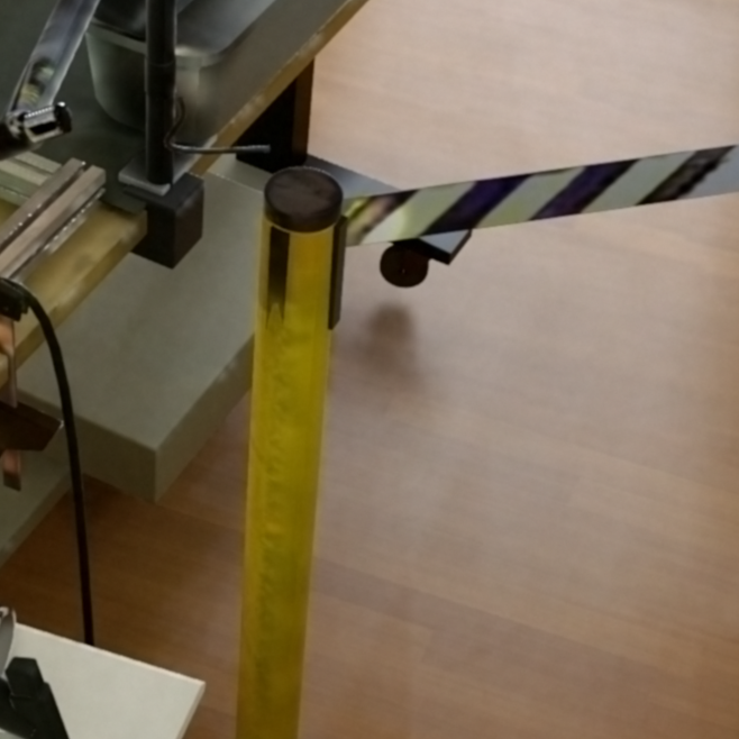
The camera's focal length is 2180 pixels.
From the lens, the black pole seen at column 18, row 698 is about 1.5 m away.
The spot at column 481, row 480 has a depth from the camera of 2.9 m.
Measured from the camera, the spot at column 541, row 730 is 2.6 m away.
Measured point to point, the black pole seen at column 18, row 698 and the spot at column 481, row 480 are 1.5 m apart.
